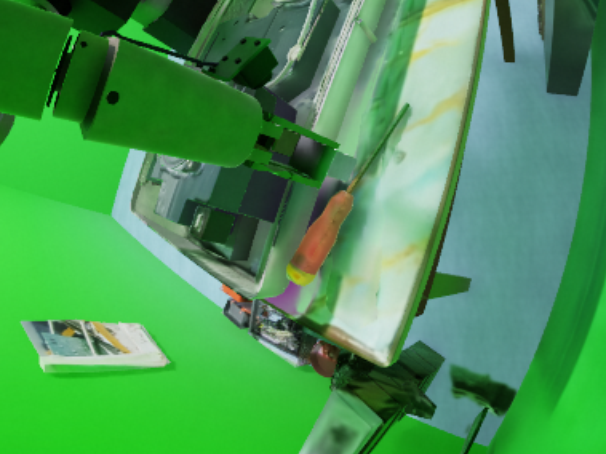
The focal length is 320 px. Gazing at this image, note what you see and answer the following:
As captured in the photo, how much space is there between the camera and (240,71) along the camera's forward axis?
0.162m

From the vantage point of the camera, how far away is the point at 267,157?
0.563 feet

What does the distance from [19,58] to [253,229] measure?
12.58 inches

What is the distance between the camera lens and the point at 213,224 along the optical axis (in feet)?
0.964

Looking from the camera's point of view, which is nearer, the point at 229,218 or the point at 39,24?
the point at 39,24

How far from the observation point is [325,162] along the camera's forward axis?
19.5cm

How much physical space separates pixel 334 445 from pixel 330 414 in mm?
62

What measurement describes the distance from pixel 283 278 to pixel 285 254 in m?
0.029

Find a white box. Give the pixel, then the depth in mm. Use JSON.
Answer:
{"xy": [333, 453], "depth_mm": 498}

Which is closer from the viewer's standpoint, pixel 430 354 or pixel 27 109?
pixel 27 109

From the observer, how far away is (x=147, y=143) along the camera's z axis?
0.120 metres

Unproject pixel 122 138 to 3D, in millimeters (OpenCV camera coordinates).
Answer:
(-73, -34, 112)

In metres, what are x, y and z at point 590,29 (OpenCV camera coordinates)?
(0.744, -0.510, 0.476)

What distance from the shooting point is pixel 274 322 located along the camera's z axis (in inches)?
48.19

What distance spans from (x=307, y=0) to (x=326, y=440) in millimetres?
732

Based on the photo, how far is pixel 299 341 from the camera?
1140 mm

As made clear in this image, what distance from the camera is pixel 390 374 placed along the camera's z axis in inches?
27.40

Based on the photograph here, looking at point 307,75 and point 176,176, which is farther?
point 307,75
